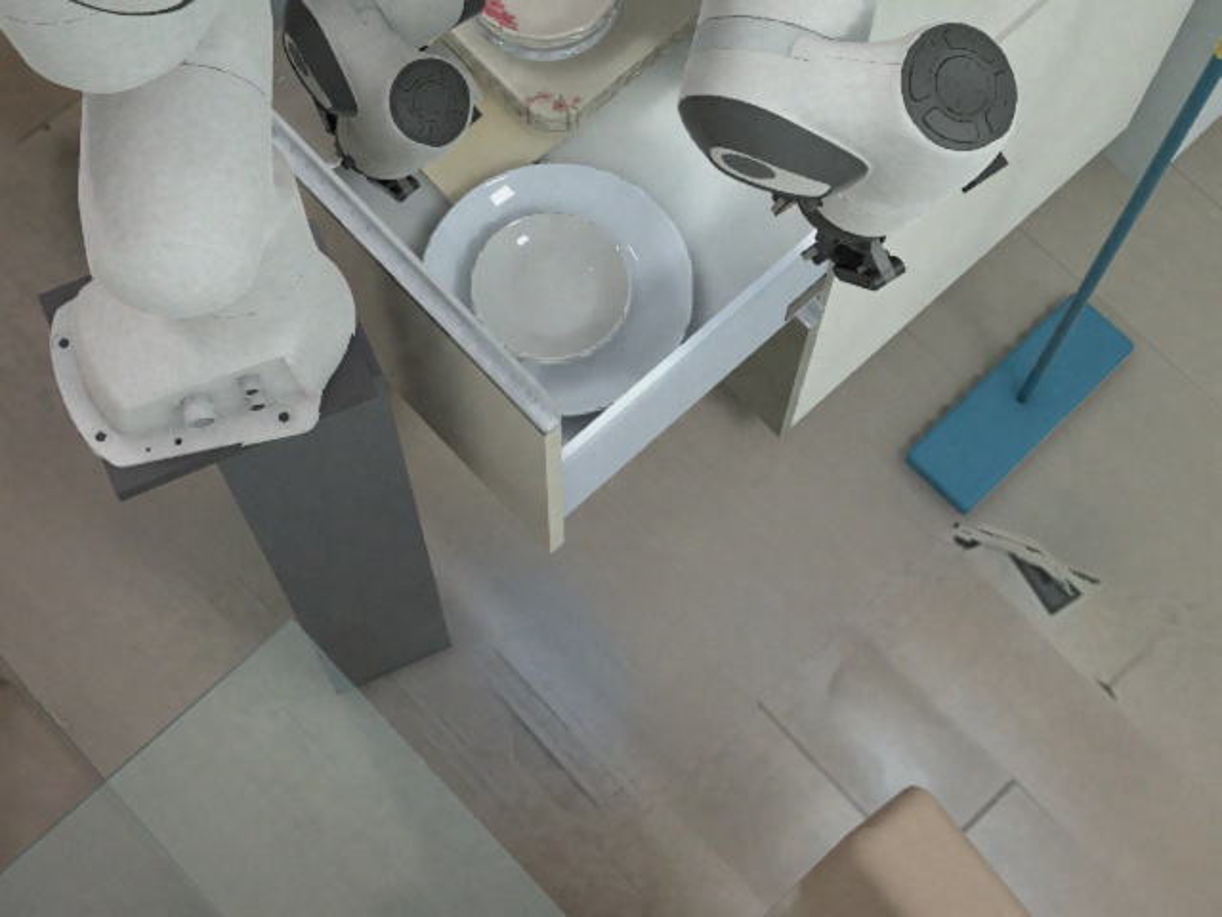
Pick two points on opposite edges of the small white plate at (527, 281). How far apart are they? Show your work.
Physical size ~ 15.1 cm
Opposite edges: (497, 231), (606, 340)
Size in pixels = sqrt((606 - 497)**2 + (340 - 231)**2) = 154 px
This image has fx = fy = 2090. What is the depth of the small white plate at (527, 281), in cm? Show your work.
Depth = focal length * physical size / size in pixels = 2090 * 15.1 / 154 = 204.9 cm
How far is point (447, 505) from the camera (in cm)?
244.5
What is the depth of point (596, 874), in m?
2.312
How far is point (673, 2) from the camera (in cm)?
204.7
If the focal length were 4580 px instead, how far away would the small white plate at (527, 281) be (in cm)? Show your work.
Depth = focal length * physical size / size in pixels = 4580 * 15.1 / 154 = 449.1 cm
